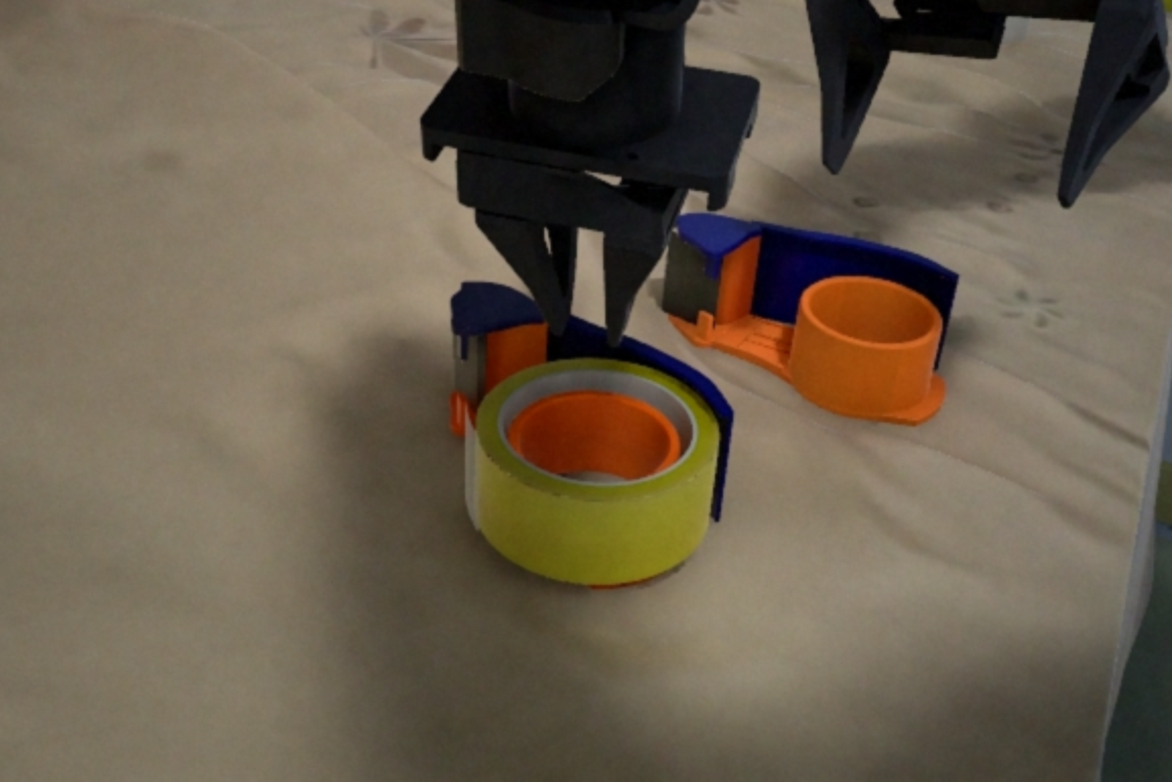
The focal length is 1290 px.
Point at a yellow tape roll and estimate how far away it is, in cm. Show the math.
Pixel: (650, 537)
Edge pixels: (479, 471), (714, 471)
Size in pixels = 714 - 479 = 235 px
Actual size ≈ 9.1 cm
Depth = focal length · actual size / size in pixels = 1290 · 9.1 / 235 = 50.0 cm
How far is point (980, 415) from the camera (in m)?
0.635
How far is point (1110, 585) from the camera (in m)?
0.531
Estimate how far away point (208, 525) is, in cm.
51.3
